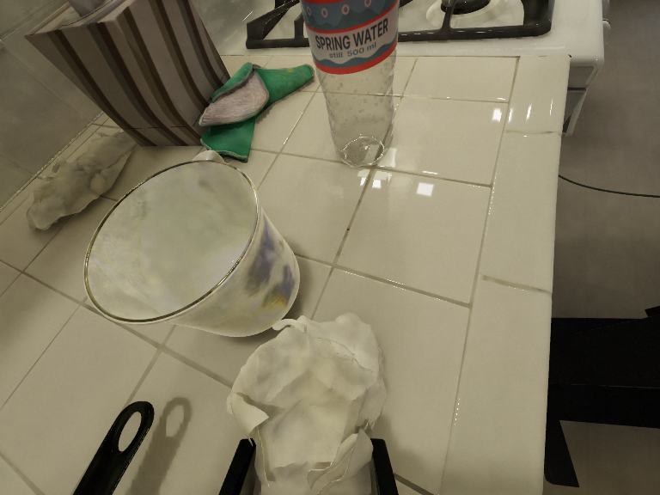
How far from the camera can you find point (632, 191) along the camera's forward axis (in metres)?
1.107

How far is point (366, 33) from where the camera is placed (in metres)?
0.146

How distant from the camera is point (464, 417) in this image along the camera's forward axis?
0.489 ft

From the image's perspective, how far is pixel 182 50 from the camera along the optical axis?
0.266m

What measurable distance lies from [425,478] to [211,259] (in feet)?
0.670

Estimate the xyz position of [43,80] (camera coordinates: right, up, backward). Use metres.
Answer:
(-0.397, 0.231, -0.342)

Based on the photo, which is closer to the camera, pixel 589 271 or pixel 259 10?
pixel 259 10

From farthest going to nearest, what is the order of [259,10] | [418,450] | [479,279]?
[259,10], [479,279], [418,450]

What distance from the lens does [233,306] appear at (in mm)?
125

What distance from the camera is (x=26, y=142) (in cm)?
34.2

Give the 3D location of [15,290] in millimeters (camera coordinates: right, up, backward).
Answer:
(-335, -46, -264)

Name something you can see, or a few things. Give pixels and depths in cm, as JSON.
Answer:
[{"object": "clear plastic water bottle", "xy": [344, 39], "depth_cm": 14.8}, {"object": "burner grate", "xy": [534, 15], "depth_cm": 29.5}, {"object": "crumpled white paper", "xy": [319, 417], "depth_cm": 9.8}, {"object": "small black pot", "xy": [102, 471], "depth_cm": 13.3}, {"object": "white mug", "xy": [199, 240], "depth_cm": 18.6}, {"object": "green cloth", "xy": [223, 136], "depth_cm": 29.5}]

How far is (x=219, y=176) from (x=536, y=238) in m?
0.227

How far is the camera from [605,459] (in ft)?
2.486

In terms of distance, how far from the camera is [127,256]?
141 mm

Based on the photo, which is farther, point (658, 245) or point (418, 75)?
point (658, 245)

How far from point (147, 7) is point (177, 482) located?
38.5cm

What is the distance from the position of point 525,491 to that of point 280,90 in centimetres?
41.9
